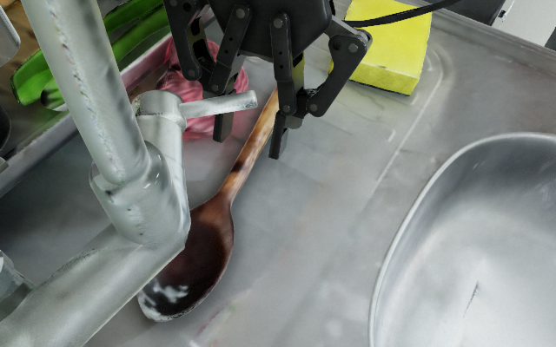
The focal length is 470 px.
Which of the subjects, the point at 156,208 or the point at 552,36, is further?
the point at 552,36

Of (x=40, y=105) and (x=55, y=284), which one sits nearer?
(x=55, y=284)

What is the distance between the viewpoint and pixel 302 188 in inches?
14.72

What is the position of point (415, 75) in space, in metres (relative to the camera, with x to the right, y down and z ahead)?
(0.125, -0.089, 0.424)

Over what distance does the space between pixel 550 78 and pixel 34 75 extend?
470 millimetres

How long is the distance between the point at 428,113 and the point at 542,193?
14.6 cm

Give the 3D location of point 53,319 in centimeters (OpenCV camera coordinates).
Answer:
(-7.1, 4.7, 14.9)

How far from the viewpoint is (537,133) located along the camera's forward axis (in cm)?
42.0

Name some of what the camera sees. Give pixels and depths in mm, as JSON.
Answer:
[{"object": "tap", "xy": [148, 152], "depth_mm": 150}]

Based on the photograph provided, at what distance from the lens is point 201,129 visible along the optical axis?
1.279 ft

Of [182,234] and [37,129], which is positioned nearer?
[182,234]

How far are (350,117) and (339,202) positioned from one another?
9.4 centimetres

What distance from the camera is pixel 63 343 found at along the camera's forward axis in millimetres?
150

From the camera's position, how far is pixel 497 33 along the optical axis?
49.6 cm

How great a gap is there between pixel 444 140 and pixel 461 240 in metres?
0.12

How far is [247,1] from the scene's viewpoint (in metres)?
0.29

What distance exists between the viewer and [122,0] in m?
0.46

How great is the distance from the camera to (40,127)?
1.166ft
